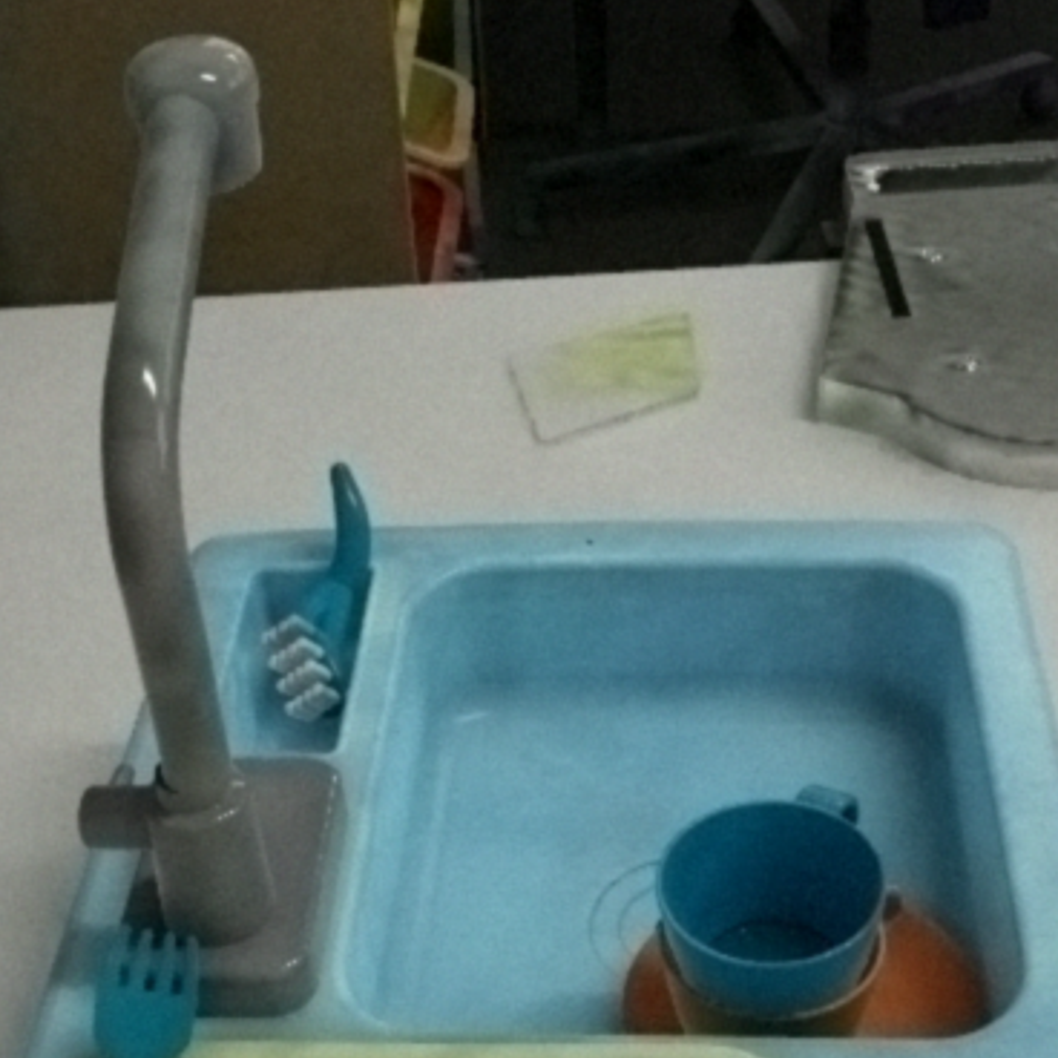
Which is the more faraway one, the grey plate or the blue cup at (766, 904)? The grey plate
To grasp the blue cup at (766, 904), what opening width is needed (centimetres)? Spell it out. Six centimetres
